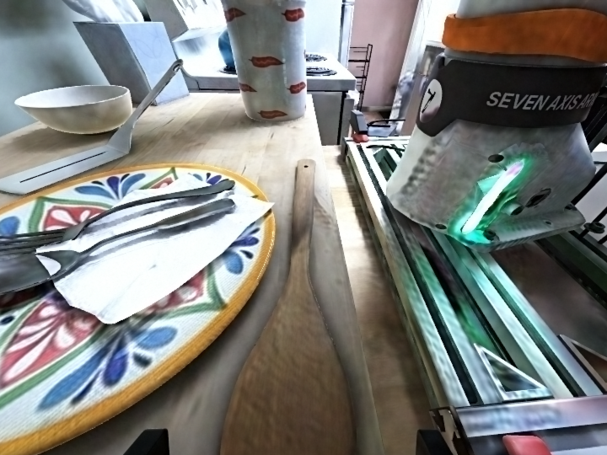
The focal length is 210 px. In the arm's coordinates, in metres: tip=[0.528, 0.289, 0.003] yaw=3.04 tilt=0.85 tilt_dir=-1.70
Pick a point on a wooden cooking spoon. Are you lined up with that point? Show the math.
Wooden cooking spoon: pixel (273, 407)
Where the gripper would land if lowered vertically: (298, 420)
Error right in the image ≈ -0.014 m
Error up in the image ≈ 0.006 m
Image right, in the arm's axes = (cos(yaw), sin(yaw)) = (cos(3.04), sin(3.04)) = (-0.995, 0.101)
Image up, in the arm's axes = (-sin(yaw), cos(yaw)) = (-0.101, -0.995)
Move = error right * image right + error up * image up = -0.014 * (-0.995, 0.101) + 0.006 * (-0.101, -0.995) = (0.013, -0.007) m
New position = tip + move = (0.528, 0.289) + (0.013, -0.007) = (0.541, 0.282) m
Length of the move = sqrt(0.013^2 + (-0.007)^2) = 0.015 m
Lined up (within 0.02 m)? 0.015 < 0.02, so yes
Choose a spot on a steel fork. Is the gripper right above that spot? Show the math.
Steel fork: pixel (66, 235)
Where the gripper would land if lowered vertically: (298, 420)
Error right in the image ≈ -0.215 m
Error up in the image ≈ 0.126 m
Image right, in the arm's axes = (cos(yaw), sin(yaw)) = (cos(3.04), sin(3.04)) = (-0.995, 0.101)
Image up, in the arm's axes = (-sin(yaw), cos(yaw)) = (-0.101, -0.995)
Move = error right * image right + error up * image up = -0.215 * (-0.995, 0.101) + 0.126 * (-0.101, -0.995) = (0.201, -0.147) m
New position = tip + move = (0.528, 0.289) + (0.201, -0.147) = (0.729, 0.142) m
Length of the move = sqrt(0.201^2 + (-0.147)^2) = 0.249 m
Lined up (within 0.02 m)? 0.249 >= 0.02, so no
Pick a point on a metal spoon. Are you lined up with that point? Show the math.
Metal spoon: pixel (13, 270)
Where the gripper would land if lowered vertically: (298, 420)
Error right in the image ≈ -0.218 m
Error up in the image ≈ 0.086 m
Image right, in the arm's axes = (cos(yaw), sin(yaw)) = (cos(3.04), sin(3.04)) = (-0.995, 0.101)
Image up, in the arm's axes = (-sin(yaw), cos(yaw)) = (-0.101, -0.995)
Move = error right * image right + error up * image up = -0.218 * (-0.995, 0.101) + 0.086 * (-0.101, -0.995) = (0.208, -0.108) m
New position = tip + move = (0.528, 0.289) + (0.208, -0.108) = (0.736, 0.181) m
Length of the move = sqrt(0.208^2 + (-0.108)^2) = 0.234 m
Lined up (within 0.02 m)? 0.234 >= 0.02, so no
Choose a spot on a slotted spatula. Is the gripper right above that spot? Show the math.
Slotted spatula: pixel (50, 172)
Where the gripper would land if lowered vertically: (298, 420)
Error right in the image ≈ -0.335 m
Error up in the image ≈ 0.245 m
Image right, in the arm's axes = (cos(yaw), sin(yaw)) = (cos(3.04), sin(3.04)) = (-0.995, 0.101)
Image up, in the arm's axes = (-sin(yaw), cos(yaw)) = (-0.101, -0.995)
Move = error right * image right + error up * image up = -0.335 * (-0.995, 0.101) + 0.245 * (-0.101, -0.995) = (0.309, -0.278) m
New position = tip + move = (0.528, 0.289) + (0.309, -0.278) = (0.837, 0.011) m
Length of the move = sqrt(0.309^2 + (-0.278)^2) = 0.416 m
Lined up (within 0.02 m)? 0.416 >= 0.02, so no
